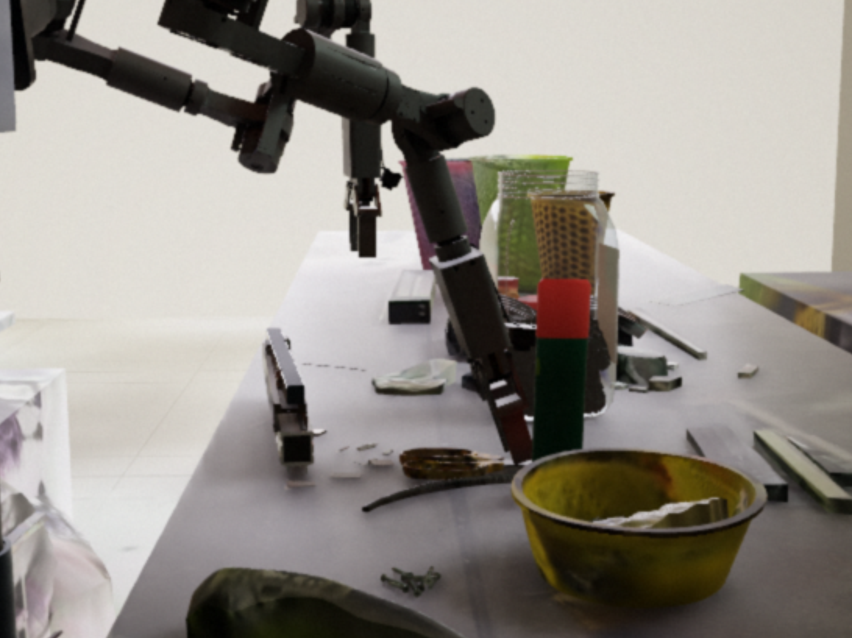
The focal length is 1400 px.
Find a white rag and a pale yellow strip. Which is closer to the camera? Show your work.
White rag: at (401, 386), depth ≈ 176.6 cm
Pale yellow strip: at (793, 460), depth ≈ 136.2 cm
Depths: 136.2 < 176.6
Closer: pale yellow strip
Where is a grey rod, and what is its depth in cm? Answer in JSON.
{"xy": [660, 331], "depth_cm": 218.2}
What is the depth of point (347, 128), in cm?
187.5
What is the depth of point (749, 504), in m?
1.05
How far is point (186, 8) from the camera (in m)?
1.07
